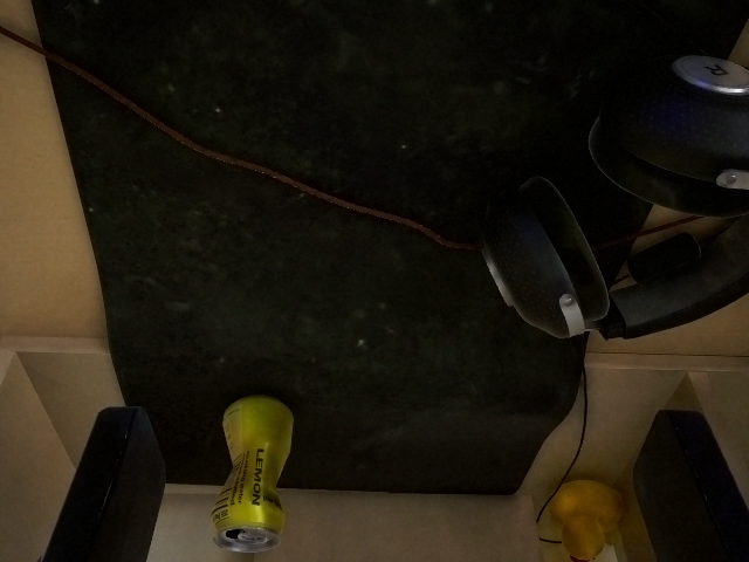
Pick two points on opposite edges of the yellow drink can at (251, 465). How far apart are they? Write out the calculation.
Real size ≈ 11.2 cm
Edge pixels: (246, 524), (258, 394)
Apparent size = √((258 − 246)² + (524 − 394)²) = 131 px
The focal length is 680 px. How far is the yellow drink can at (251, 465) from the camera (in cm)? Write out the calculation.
Depth = focal length × real size ÷ apparent size = 680 × 11.2 ÷ 131 = 58.1 cm
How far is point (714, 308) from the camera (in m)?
0.493
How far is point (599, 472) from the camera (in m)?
0.728
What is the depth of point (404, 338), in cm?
57.1
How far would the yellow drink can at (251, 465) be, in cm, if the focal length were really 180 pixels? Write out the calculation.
Depth = focal length × real size ÷ apparent size = 180 × 11.2 ÷ 131 = 15.4 cm
